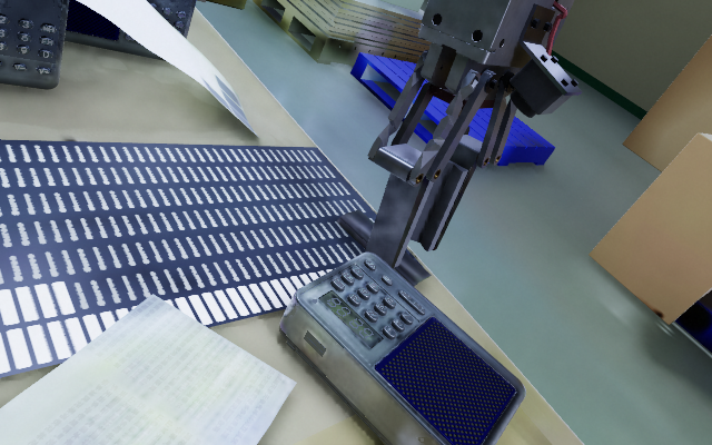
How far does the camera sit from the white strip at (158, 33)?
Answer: 35 cm
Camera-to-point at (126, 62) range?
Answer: 41 cm
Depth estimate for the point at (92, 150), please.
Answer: 30 cm
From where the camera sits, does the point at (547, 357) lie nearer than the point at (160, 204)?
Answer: no
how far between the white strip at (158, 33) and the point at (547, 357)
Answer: 168 cm
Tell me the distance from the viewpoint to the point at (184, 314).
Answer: 24 cm
